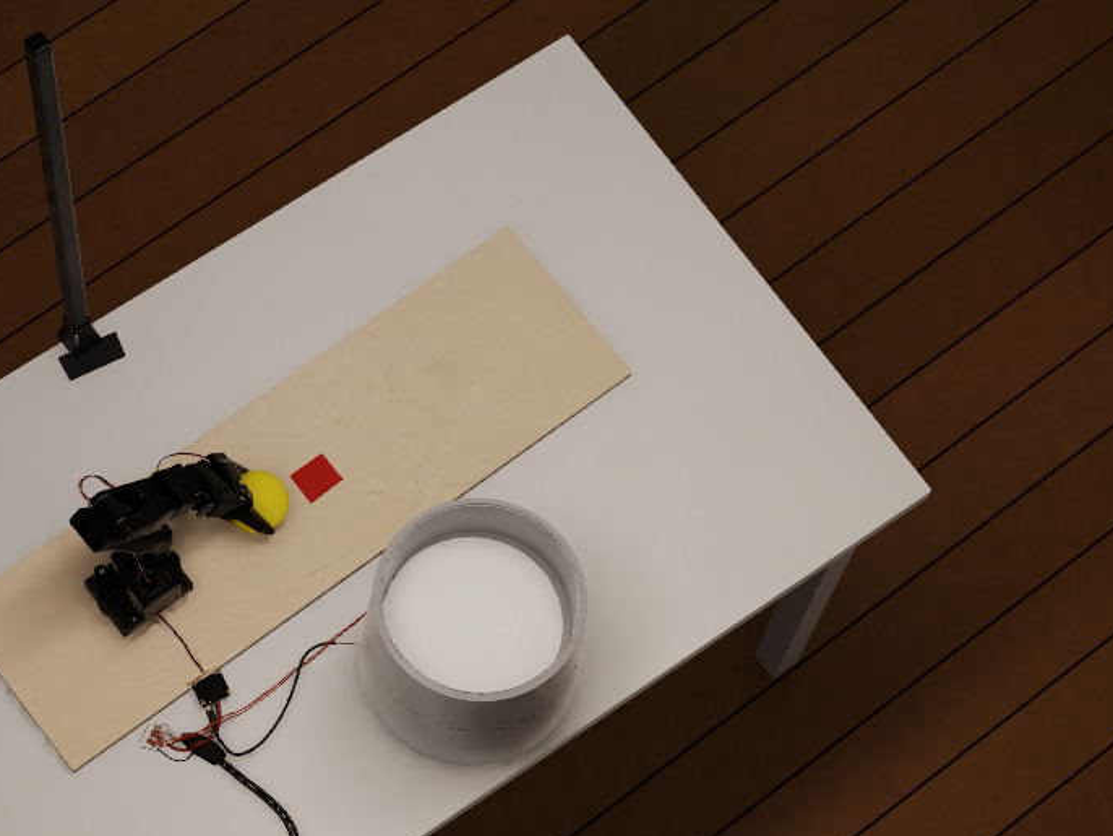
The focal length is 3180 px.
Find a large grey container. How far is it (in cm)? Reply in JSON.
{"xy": [489, 572], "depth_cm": 360.9}
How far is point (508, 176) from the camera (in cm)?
396.2
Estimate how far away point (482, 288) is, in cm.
389.2
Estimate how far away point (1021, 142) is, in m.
4.830
